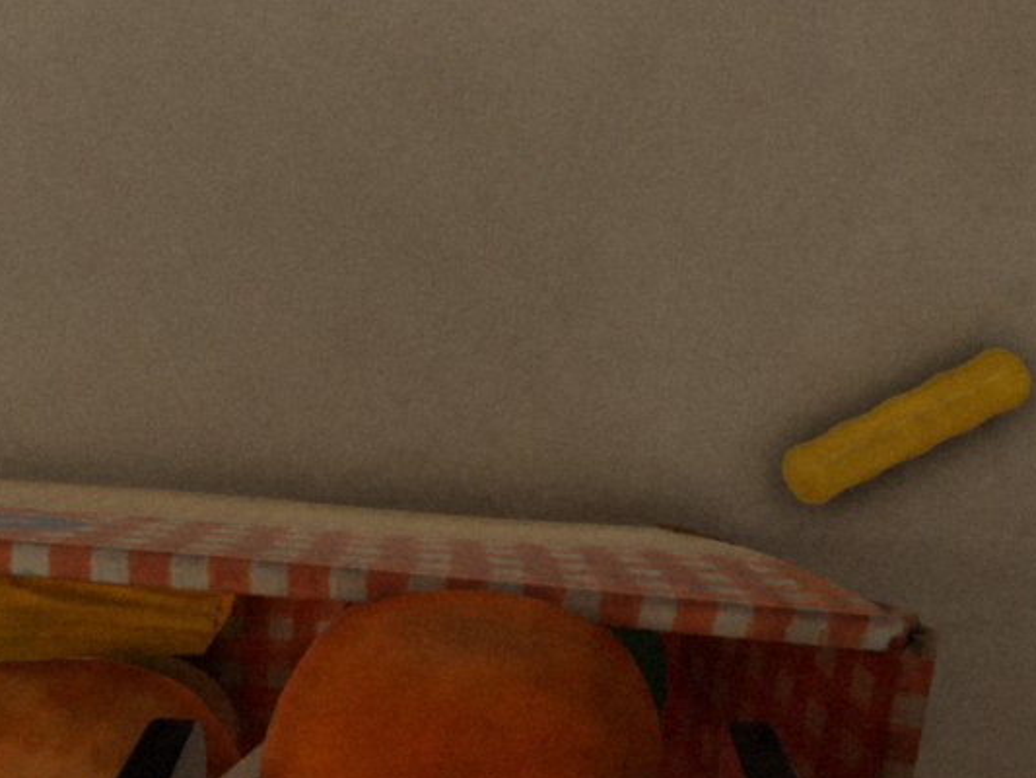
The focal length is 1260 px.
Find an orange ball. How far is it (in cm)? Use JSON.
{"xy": [504, 773], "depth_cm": 15.2}
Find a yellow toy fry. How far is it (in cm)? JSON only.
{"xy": [825, 473], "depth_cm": 26.1}
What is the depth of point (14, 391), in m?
0.267
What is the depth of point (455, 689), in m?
0.154
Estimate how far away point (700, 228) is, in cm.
26.0
